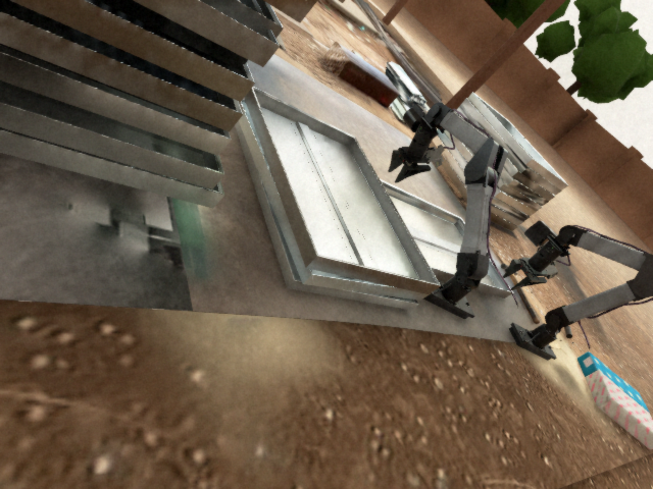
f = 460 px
Q1. What depth does the camera see the point at column 193, row 231 at?
(a) 13.3 inches
(b) 21.1 inches
(c) 33.7 inches
(d) 8.3 inches
A1. (c)

Q2. What depth does the camera see the tray at pixel column 293, row 282 at?
(a) 35.1 inches
(b) 70.4 inches
(c) 141.0 inches
A2. (a)

Q3. What depth does the camera see the point at column 639, row 299 at?
(a) 52.7 inches
(b) 34.4 inches
(c) 80.8 inches
A3. (a)

Q4. What depth does the camera see the point at column 205, row 89 at?
(a) 16.1 inches
(b) 31.7 inches
(c) 62.2 inches
A4. (b)

Q5. What depth does the camera see the point at column 491, row 123 at?
(a) 92.7 inches
(b) 40.6 inches
(c) 26.9 inches
(d) 61.4 inches
A5. (a)

Q6. What depth does the camera see the point at column 6, row 99 at?
(a) 25.9 inches
(b) 13.4 inches
A6. (a)

